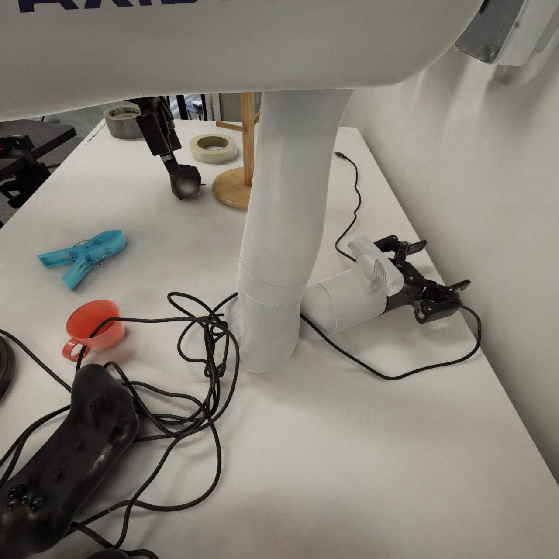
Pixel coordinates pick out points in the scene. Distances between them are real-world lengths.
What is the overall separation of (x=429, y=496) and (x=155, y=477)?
272 mm

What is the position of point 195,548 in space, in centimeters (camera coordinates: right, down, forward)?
(-7.3, 23.5, 24.9)

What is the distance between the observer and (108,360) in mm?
355

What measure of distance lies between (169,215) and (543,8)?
0.581 m

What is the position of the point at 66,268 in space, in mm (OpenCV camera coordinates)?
(-335, -17, 448)

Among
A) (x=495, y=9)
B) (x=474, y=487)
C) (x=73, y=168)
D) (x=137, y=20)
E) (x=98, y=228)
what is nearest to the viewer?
(x=137, y=20)

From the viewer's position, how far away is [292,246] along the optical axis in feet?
0.745

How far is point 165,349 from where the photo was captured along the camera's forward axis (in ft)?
1.211

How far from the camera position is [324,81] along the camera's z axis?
12.5 centimetres

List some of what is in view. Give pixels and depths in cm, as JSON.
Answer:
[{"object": "black game controller", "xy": [85, 457], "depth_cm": 24.9}, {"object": "beige tape roll", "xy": [211, 158], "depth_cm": 68.2}, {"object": "wooden mug tree", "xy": [229, 181], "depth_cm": 61.9}, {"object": "blue plastic clamp", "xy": [116, 239], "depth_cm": 46.6}, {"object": "black faceted block", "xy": [190, 185], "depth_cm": 56.2}]

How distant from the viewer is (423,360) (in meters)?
0.381

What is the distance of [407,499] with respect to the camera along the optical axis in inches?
11.04

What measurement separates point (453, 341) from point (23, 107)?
0.481 meters

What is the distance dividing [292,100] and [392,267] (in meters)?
0.219

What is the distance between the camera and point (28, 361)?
34.8 cm

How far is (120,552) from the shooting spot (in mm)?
226

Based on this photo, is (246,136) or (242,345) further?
(246,136)

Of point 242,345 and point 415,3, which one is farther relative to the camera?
point 242,345
